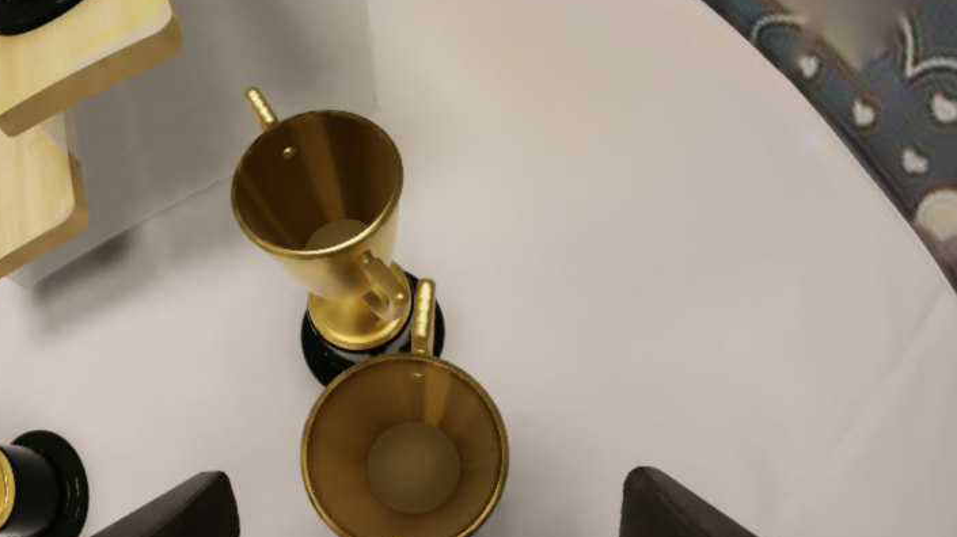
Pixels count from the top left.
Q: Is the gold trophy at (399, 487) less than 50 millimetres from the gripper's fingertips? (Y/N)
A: Y
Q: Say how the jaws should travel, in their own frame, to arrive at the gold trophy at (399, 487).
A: left: 6 millimetres, down: 16 millimetres, forward: 20 millimetres
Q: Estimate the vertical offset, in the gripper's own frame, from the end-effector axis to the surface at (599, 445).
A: down: 44 millimetres
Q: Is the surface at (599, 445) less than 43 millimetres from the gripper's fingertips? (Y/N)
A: N
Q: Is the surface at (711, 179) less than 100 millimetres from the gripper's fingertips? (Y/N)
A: N
